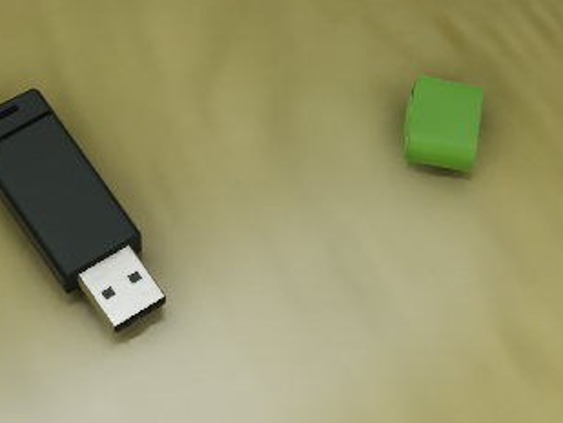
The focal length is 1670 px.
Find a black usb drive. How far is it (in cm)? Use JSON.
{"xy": [108, 248], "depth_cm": 32.2}
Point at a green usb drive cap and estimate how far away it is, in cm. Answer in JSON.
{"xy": [438, 124], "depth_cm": 34.3}
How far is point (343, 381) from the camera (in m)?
0.33
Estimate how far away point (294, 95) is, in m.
0.35
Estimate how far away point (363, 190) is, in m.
0.34
